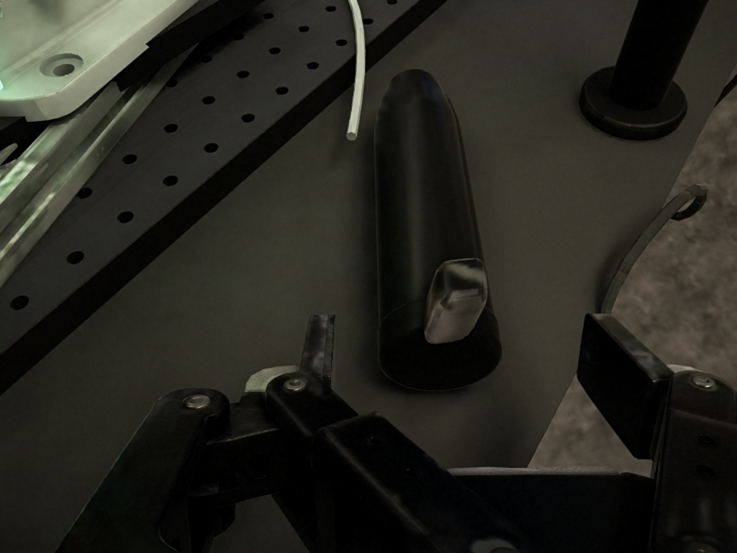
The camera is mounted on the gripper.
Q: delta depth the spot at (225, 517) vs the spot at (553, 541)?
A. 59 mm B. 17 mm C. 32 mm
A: C
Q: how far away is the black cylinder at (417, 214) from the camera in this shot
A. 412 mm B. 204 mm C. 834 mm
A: B
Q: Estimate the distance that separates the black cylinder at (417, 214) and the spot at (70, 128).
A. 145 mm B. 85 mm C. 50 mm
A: A
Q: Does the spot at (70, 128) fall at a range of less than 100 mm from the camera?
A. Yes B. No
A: B
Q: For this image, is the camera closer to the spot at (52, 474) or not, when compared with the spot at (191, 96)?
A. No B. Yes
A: B
